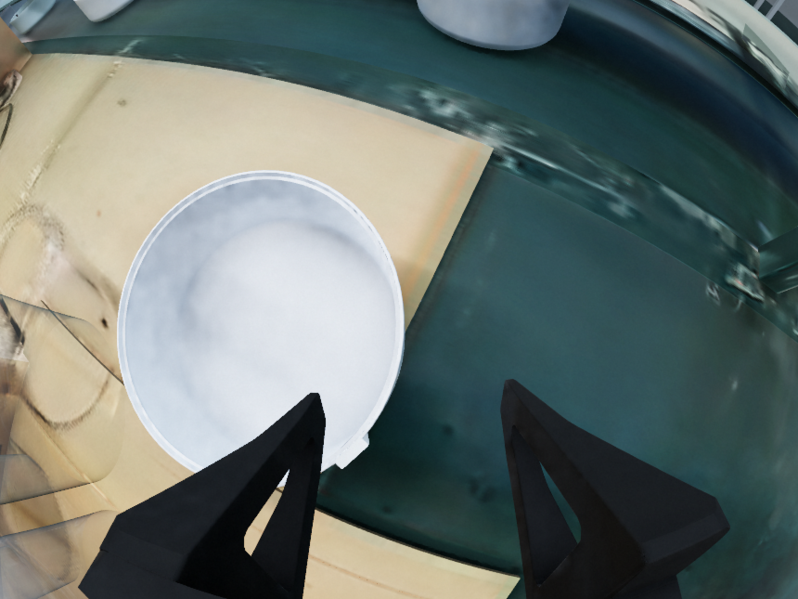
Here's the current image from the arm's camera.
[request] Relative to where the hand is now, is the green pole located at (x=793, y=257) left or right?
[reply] Confirmed: right.
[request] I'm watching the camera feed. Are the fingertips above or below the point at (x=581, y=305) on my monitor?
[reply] In the camera image, the fingertips are below the point at (x=581, y=305).
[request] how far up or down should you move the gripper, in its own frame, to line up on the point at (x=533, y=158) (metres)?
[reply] It's 0.055m up in the gripper's frame.
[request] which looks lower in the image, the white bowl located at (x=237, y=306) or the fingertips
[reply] In the image, the fingertips appear lower than the white bowl located at (x=237, y=306).
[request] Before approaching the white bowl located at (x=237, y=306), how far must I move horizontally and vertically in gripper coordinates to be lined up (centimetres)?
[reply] Move 12.5cm left and 4.3cm down.
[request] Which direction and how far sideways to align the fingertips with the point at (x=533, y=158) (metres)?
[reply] Something like 0.103m right.
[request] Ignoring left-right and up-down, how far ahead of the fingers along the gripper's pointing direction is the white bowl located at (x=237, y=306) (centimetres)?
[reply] The white bowl located at (x=237, y=306): 12.8cm.
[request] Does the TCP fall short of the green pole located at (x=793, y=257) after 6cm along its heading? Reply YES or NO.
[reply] YES.
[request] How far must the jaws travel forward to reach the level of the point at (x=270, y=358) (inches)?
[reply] Roughly 4.1in ahead of the tips.
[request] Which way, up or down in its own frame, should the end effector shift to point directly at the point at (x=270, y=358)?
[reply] You'd move down.
